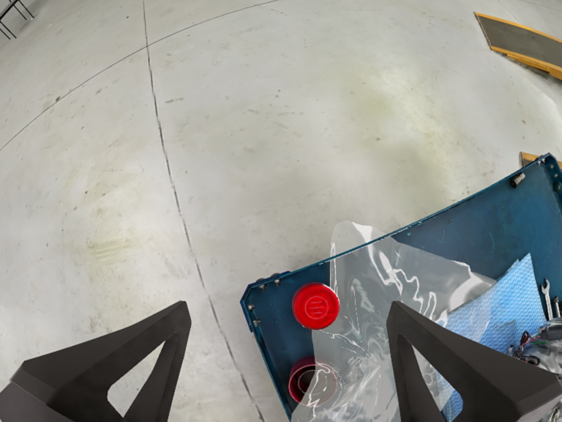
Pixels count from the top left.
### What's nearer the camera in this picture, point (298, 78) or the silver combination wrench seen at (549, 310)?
the silver combination wrench seen at (549, 310)

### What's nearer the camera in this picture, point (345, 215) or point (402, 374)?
point (402, 374)

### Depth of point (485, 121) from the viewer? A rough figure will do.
1.23m

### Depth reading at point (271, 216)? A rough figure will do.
1.15m

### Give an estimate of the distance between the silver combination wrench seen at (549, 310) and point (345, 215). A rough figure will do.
0.89m

